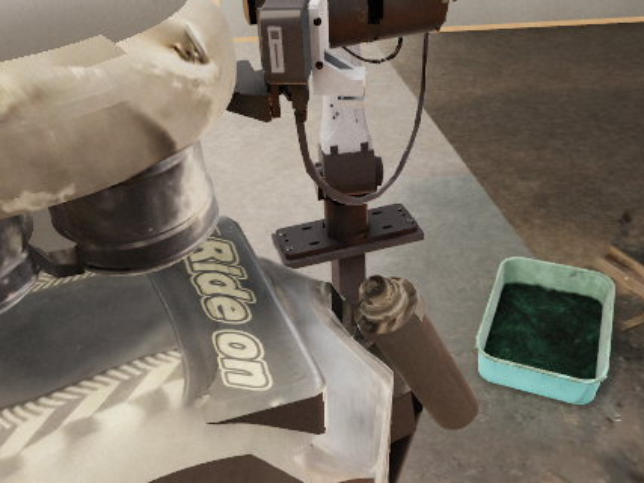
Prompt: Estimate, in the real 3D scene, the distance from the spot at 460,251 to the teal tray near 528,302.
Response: That's roughly 319 mm.

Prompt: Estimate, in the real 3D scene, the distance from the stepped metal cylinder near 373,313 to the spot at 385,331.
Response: That's roughly 18 mm.

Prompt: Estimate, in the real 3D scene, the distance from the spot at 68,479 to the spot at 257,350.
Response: That's roughly 135 mm.

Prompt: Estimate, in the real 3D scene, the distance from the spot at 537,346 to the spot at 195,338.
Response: That's roughly 1515 mm.

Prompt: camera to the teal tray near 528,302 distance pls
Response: Its depth is about 1895 mm.

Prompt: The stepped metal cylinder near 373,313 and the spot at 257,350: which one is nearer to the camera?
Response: The spot at 257,350 sits closer.

